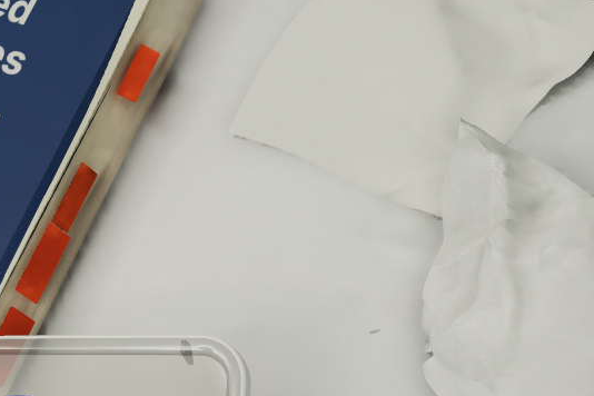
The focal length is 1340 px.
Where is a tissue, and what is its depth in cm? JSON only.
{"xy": [432, 39], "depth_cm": 60.4}
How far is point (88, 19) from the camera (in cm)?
61.3
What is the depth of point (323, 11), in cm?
63.4
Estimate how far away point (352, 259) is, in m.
0.58
